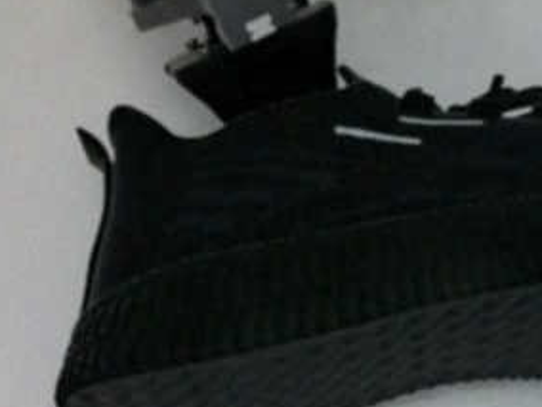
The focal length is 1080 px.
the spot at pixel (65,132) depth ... 43.3 cm.
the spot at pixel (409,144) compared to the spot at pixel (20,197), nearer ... The spot at pixel (409,144).
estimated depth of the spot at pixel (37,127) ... 43.6 cm.
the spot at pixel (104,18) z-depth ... 46.6 cm.
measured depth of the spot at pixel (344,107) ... 32.4 cm.
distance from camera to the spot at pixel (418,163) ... 30.7 cm.
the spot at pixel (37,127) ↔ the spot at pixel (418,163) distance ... 18.6 cm.
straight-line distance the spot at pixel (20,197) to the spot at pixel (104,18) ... 9.3 cm.
